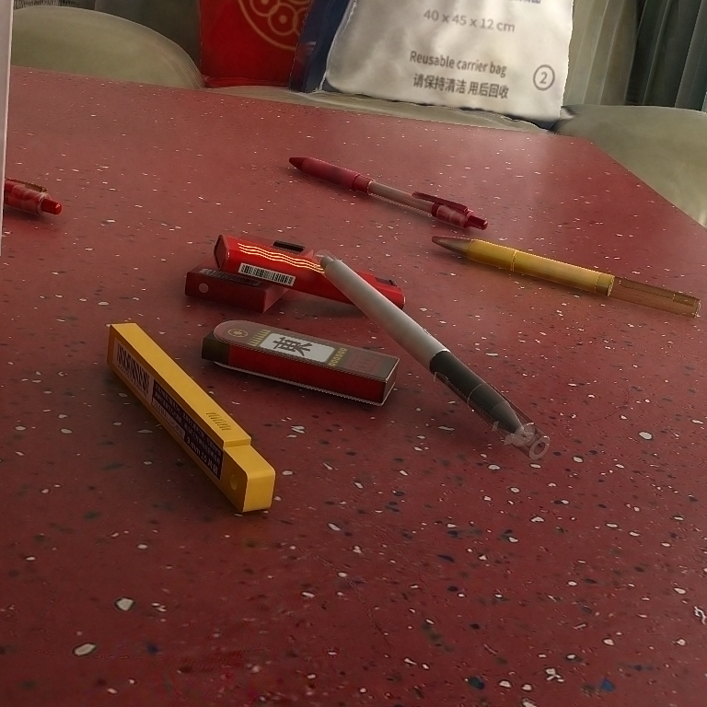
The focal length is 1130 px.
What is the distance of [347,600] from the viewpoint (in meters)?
0.273

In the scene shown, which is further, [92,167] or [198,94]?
[198,94]

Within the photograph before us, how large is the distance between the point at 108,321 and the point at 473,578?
0.188 metres

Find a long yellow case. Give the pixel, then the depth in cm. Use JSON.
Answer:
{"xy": [128, 357], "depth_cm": 36.3}

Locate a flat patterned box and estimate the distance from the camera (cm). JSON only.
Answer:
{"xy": [233, 345], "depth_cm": 38.8}

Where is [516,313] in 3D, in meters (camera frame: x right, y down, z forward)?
(0.073, -0.018, 0.502)

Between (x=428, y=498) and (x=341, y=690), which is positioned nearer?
(x=341, y=690)

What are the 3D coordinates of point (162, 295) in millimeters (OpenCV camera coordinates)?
(-77, -23, 452)

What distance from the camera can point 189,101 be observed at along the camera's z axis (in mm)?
849

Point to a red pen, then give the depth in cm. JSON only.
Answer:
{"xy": [21, 201], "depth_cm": 51.8}

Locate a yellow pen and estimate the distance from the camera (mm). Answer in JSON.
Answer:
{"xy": [570, 278], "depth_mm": 550}

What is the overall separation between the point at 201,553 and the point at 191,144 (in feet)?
1.552

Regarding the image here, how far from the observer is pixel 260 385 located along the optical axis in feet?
1.267

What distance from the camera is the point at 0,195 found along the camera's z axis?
0.078 meters

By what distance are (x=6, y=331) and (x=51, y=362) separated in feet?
0.093

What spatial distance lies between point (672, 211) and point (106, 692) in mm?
599

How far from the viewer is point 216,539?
0.290m

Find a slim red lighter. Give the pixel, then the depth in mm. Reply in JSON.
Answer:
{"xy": [314, 283], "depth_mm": 453}

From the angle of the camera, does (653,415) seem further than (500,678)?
Yes

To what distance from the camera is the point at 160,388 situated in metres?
0.342

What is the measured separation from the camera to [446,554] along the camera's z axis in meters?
0.301

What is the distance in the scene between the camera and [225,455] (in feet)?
1.012
